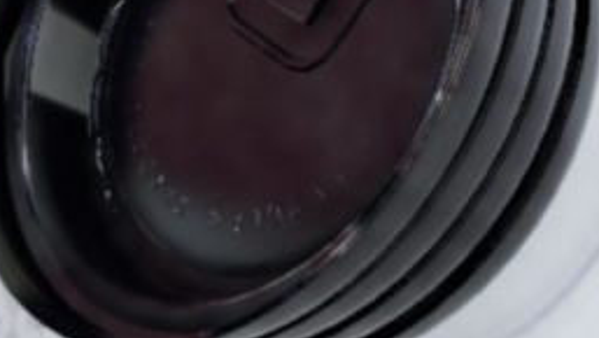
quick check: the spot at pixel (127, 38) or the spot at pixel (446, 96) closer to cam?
Going with the spot at pixel (446, 96).
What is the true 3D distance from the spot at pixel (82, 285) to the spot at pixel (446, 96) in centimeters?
Around 5.6 centimetres.
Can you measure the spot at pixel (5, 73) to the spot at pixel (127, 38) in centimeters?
I'd say 1.8 centimetres.
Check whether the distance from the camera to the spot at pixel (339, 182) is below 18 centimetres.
yes
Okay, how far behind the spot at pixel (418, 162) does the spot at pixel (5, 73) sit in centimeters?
Just about 5.3 centimetres.
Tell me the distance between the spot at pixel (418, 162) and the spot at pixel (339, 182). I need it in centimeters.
Straight line: 2.3 centimetres.
